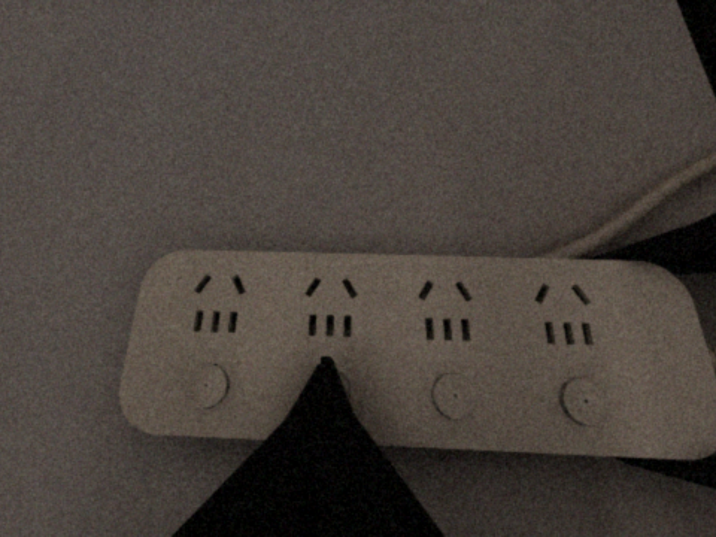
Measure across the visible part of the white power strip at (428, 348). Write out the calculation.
Actual span ~ 6.7 cm
Edges: (423, 447), (433, 255)
Span in pixels = sqrt((433 - 423)**2 + (447 - 255)**2) = 192 px
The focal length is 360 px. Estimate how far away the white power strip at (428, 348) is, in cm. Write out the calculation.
Distance = focal length * actual span / span in pixels = 360 * 6.7 / 192 = 12.6 cm
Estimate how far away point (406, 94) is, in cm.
20.1
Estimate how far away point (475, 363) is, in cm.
12.3
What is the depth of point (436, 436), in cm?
11.6
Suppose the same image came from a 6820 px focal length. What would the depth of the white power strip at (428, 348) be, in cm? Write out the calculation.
Distance = focal length * actual span / span in pixels = 6820 * 6.7 / 192 = 238.0 cm
